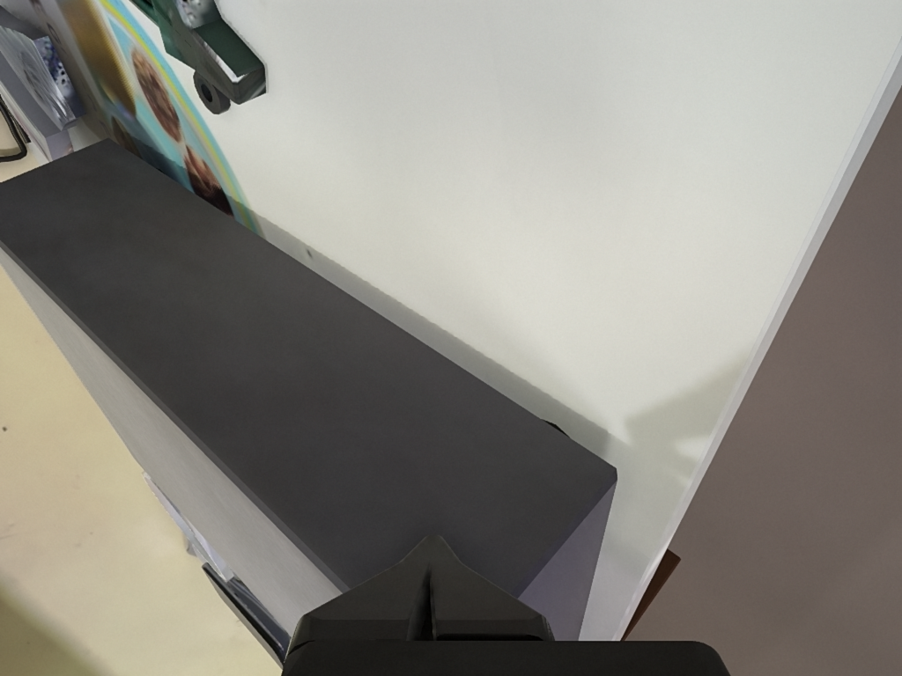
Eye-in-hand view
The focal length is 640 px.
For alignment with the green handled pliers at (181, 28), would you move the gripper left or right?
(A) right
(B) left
B
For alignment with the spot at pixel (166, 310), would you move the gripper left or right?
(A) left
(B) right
A
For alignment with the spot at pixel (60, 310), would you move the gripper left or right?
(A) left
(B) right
A
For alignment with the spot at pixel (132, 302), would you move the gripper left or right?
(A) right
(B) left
B
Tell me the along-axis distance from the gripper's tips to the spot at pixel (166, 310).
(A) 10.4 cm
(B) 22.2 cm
A
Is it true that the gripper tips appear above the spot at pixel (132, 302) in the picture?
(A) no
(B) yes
A
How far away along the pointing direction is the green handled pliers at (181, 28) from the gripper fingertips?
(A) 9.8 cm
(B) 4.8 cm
A
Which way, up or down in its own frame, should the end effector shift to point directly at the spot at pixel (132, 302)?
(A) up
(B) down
A
